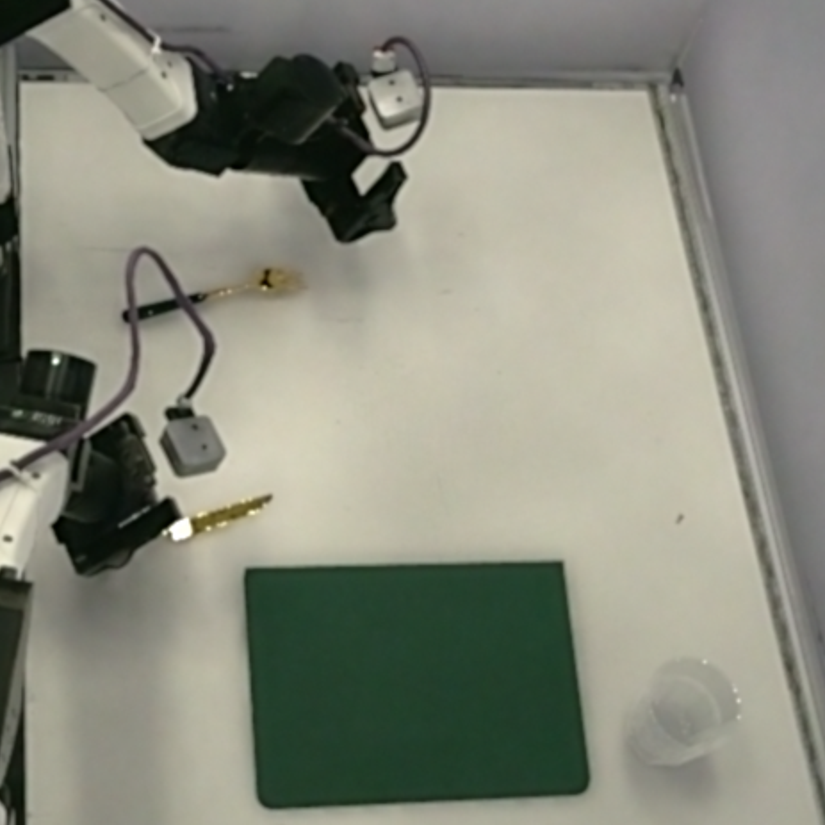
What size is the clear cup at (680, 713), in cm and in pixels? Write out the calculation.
Real span ≈ 8.2 cm
Endpoints: (643, 688), (725, 744)
Apparent span = √((725 − 643)² + (744 − 688)²) = 99 px
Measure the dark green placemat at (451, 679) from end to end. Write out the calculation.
Real span ≈ 30.0 cm
Endpoints: (249, 689), (578, 674)
Apparent span = √((578 − 249)² + (689 − 674)²) = 329 px
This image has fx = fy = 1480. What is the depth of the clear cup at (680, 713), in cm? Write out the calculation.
Distance = focal length × real span / apparent span = 1480 × 8.2 / 99 = 122.6 cm
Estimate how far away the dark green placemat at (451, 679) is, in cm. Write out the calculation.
Distance = focal length × real span / apparent span = 1480 × 30.0 / 329 = 135.0 cm
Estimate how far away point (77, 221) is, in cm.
150.4
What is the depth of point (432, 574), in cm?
135.9
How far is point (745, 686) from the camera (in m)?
1.38
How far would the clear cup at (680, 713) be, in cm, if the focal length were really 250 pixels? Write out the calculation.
Distance = focal length × real span / apparent span = 250 × 8.2 / 99 = 20.7 cm
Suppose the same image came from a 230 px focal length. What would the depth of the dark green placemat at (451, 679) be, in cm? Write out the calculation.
Distance = focal length × real span / apparent span = 230 × 30.0 / 329 = 21.0 cm
